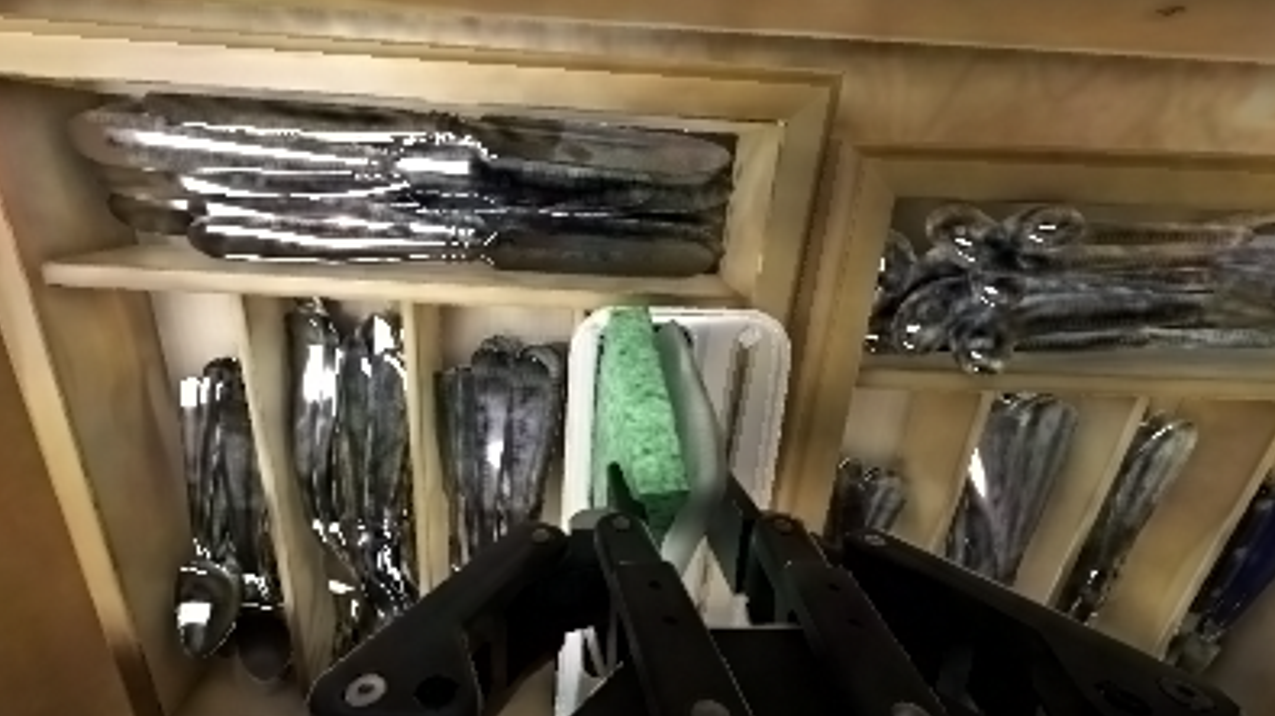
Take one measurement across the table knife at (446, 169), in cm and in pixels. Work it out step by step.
Actual span ≈ 22.2 cm
Edge pixels: (65, 134), (654, 189)
Span in pixels = sqrt((654 - 65)^2 + (189 - 134)^2) = 592 px
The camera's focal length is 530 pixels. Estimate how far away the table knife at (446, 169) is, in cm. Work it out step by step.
Depth = focal length * actual span / span in pixels = 530 * 22.2 / 592 = 19.9 cm
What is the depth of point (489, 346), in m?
0.247
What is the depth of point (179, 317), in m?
0.252
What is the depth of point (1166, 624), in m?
0.270
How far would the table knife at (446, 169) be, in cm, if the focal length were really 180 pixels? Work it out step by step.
Depth = focal length * actual span / span in pixels = 180 * 22.2 / 592 = 6.8 cm
